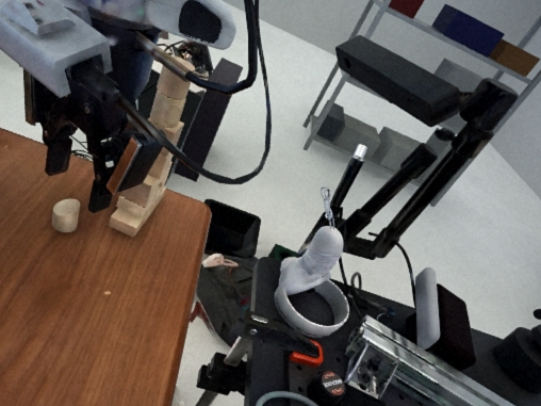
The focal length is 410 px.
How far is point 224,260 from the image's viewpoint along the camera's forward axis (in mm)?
1383

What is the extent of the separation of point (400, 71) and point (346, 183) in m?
0.162

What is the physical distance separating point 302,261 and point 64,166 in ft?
0.938

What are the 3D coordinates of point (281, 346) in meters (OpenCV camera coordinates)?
(0.012, 0.154, 0.436)

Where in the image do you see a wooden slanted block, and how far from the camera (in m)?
[126, 221], 0.426 m

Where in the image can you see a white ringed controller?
(328, 246)

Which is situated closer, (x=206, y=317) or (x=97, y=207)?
(x=97, y=207)

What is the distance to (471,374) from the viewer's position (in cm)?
56.8

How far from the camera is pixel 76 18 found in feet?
0.727

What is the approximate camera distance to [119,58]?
288mm

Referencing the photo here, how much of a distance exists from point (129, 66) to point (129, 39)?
0.020 m

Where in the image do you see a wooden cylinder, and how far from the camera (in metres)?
[63,208], 0.390 metres

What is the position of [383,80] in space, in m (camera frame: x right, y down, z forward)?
(0.118, -0.127, 0.440)

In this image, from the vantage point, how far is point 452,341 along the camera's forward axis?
46.6cm

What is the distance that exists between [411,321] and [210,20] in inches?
18.27

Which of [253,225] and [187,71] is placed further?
[253,225]

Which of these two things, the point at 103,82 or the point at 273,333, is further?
the point at 273,333

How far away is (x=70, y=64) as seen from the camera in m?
0.206

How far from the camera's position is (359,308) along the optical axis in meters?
0.578

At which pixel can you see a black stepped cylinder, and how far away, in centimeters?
[529, 362], 57.6 centimeters

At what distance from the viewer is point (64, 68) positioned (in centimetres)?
20.4
